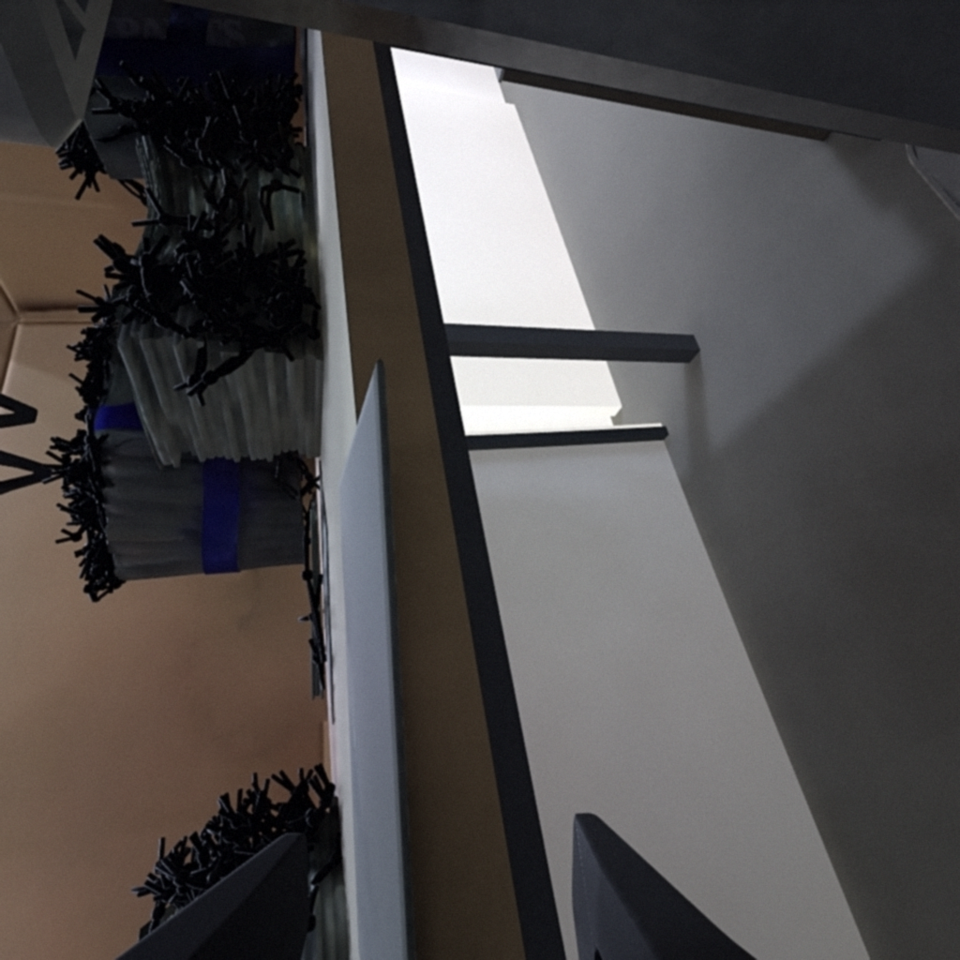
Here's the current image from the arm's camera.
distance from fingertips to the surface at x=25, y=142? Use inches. I'd put it at 5.5 inches.
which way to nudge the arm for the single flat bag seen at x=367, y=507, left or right The answer is left.
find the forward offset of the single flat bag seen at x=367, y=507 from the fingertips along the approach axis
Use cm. Still 5.4 centimetres.
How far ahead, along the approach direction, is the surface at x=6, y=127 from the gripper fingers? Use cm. I'd say 3.3 centimetres.
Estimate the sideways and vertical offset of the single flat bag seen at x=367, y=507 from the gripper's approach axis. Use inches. It's 0.8 inches to the left and 1.6 inches up in the gripper's frame.
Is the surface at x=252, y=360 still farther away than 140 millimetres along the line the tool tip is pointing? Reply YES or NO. YES
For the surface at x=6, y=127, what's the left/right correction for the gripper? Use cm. From here, 7.6 centimetres to the left.
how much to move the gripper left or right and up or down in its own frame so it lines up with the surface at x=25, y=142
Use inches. Aligning the claw with the surface at x=25, y=142 in the gripper frame takes 3.0 inches to the left and 4.3 inches up.
